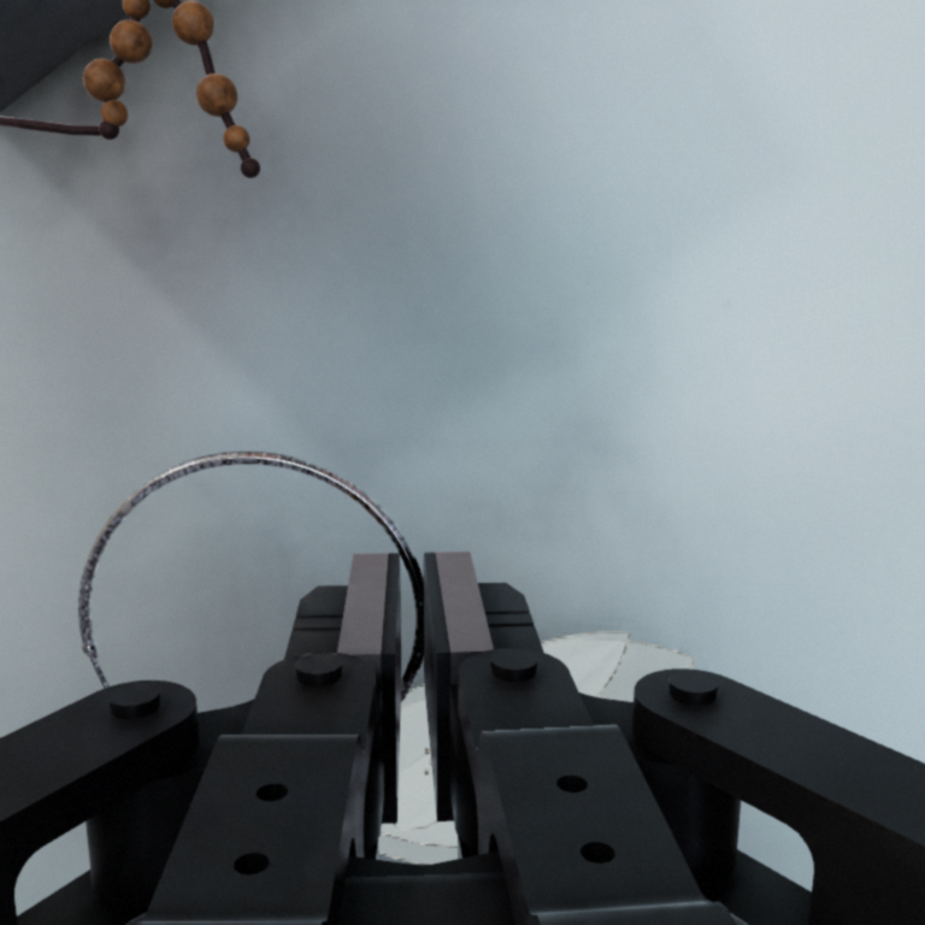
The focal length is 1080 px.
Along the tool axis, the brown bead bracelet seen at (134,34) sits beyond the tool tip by 3.0 cm.
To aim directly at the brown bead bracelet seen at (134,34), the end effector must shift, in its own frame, up.
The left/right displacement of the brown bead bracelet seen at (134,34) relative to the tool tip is 4.0 cm left.
